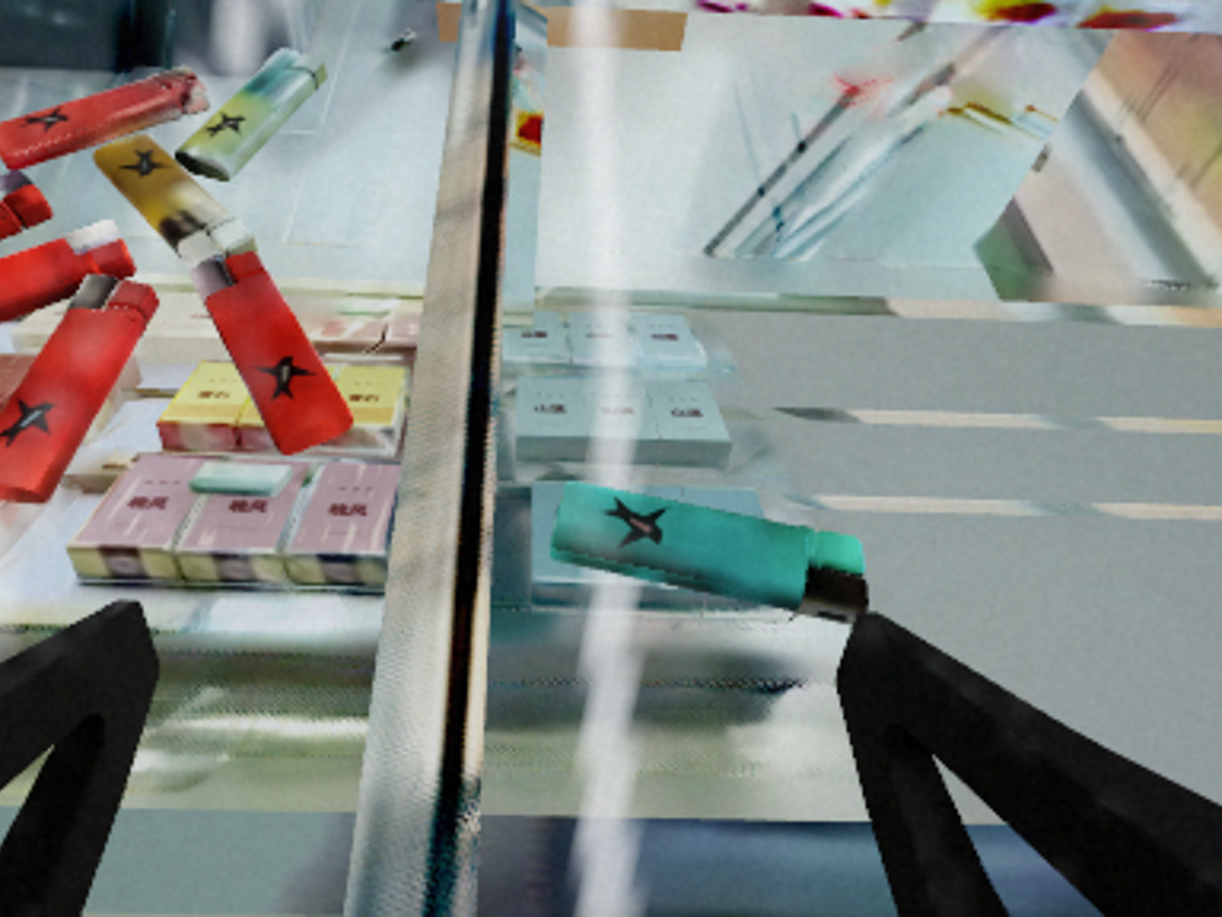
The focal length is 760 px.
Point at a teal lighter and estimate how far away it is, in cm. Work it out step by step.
Pixel: (647, 523)
Edges: (556, 517), (868, 584)
Size in pixels = sqrt((868 - 556)**2 + (584 - 517)**2) = 319 px
Physical size ~ 8.0 cm
Depth = focal length * physical size / size in pixels = 760 * 8.0 / 319 = 19.1 cm
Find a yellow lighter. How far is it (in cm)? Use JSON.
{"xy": [160, 176], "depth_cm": 27.4}
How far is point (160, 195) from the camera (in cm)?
26.8
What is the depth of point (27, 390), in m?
0.218
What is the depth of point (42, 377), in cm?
22.0
